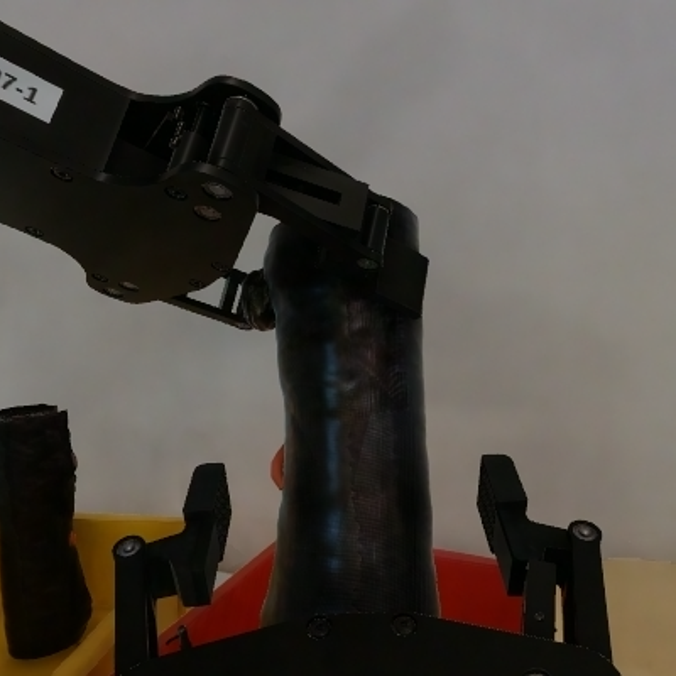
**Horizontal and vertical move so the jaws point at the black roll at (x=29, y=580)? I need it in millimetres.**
203 mm to the left, 212 mm down

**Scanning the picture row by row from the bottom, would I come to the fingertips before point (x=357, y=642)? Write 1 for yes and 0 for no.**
0

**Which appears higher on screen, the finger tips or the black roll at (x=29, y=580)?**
the finger tips

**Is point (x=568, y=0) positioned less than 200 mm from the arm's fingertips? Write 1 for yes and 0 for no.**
0

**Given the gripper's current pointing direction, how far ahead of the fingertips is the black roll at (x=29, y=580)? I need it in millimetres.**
153 mm

